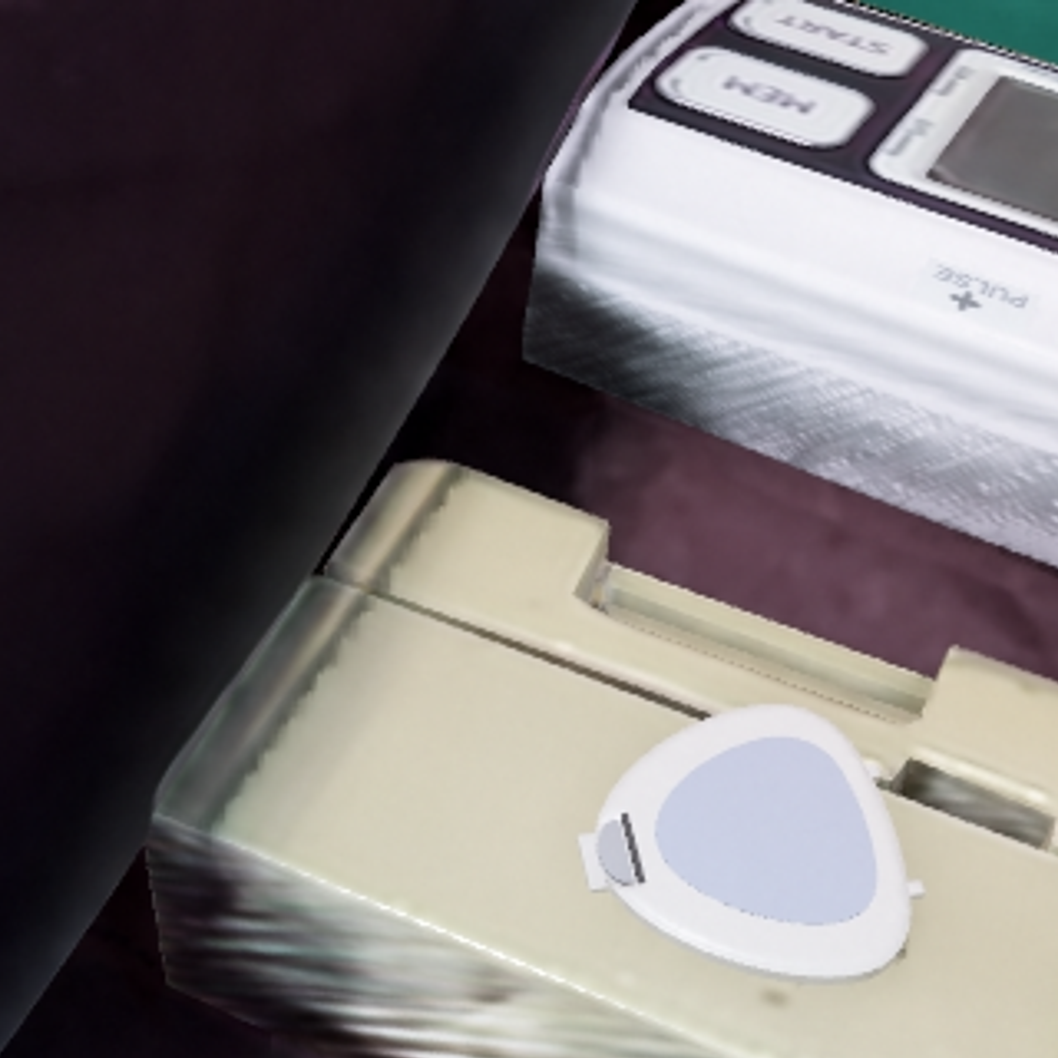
Prompt: how wide the white rounded casing is? Use cm. Answer in JSON.
Response: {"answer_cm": 3.4}

Prompt: Next, the distance between the white rounded casing at 758,874 and the beige rectangular block at 421,735. Use cm. Answer in JSON.
Response: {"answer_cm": 4.1}

